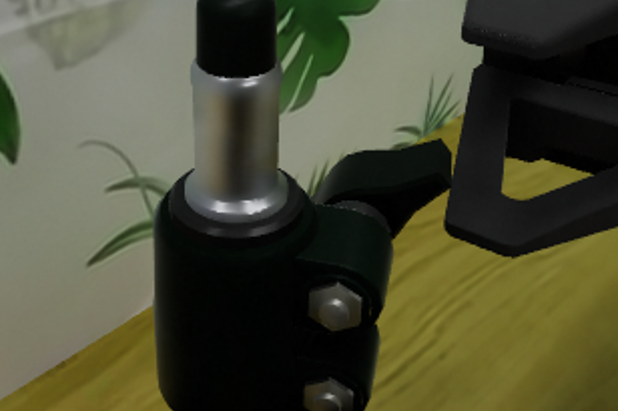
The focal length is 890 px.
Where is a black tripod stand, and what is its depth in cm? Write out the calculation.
Pixel: (273, 329)
Edges: (152, 221), (391, 269)
Size in the image = √((391 - 152)² + (269 - 221)²) = 244 px
Actual size ≈ 3.7 cm
Depth = focal length × actual size / size in the image = 890 × 3.7 / 244 = 13.5 cm
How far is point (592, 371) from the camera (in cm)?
49.6
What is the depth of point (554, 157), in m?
0.23
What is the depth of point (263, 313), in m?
0.13
